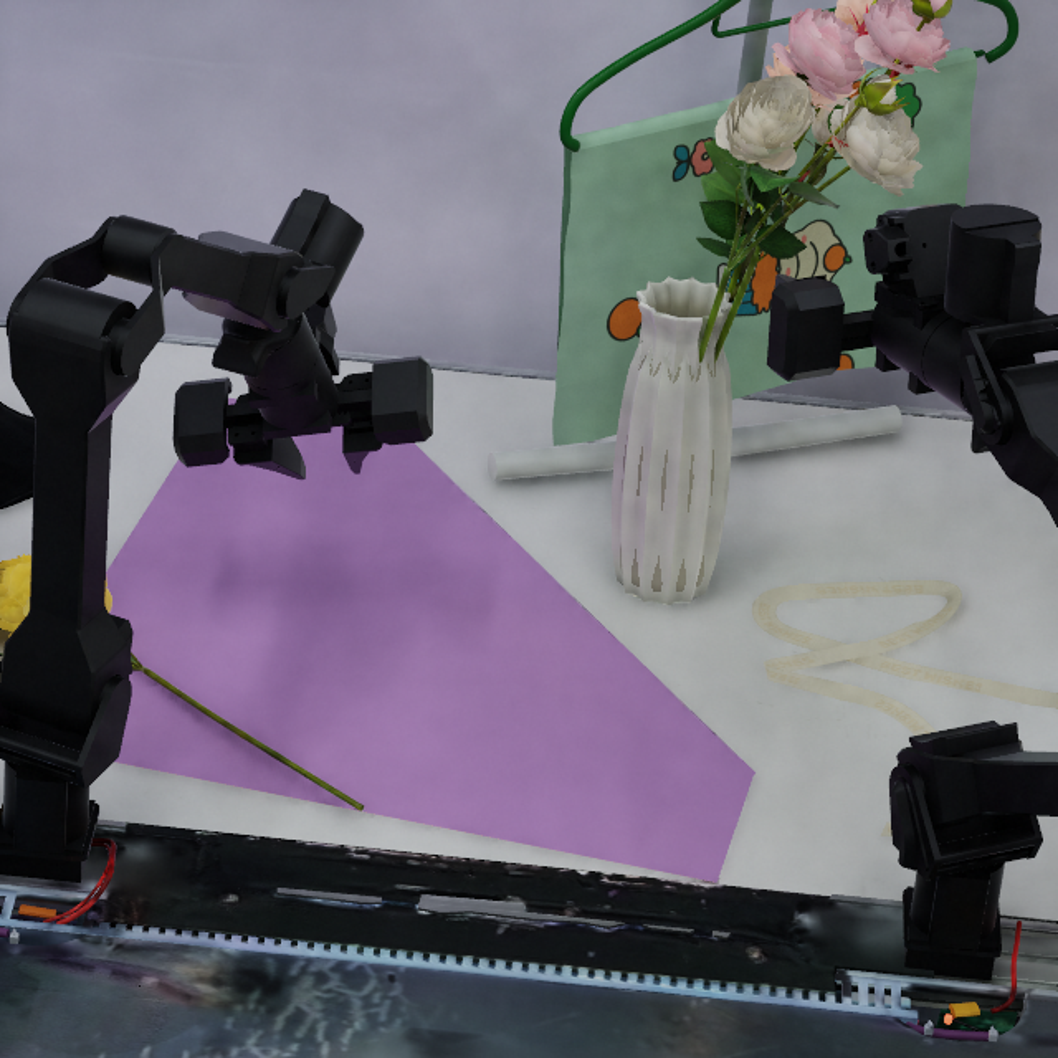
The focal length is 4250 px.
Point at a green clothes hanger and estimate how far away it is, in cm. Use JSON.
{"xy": [615, 66], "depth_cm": 311.0}
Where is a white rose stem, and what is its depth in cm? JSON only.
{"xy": [867, 118], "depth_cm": 289.9}
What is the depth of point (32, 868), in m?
2.829
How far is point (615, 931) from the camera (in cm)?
283.6
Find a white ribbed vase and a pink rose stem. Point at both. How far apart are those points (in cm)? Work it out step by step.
White ribbed vase: at (657, 425), depth ≈ 313.3 cm
Pink rose stem: at (911, 32), depth ≈ 293.2 cm
Gap across the image ≈ 31.6 cm
Depth gap = 313.3 − 293.2 = 20.1 cm
Total distance = √(gap across the image² + depth gap²) = √(31.6² + 20.1²) = 37.5 cm
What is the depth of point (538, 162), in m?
3.461
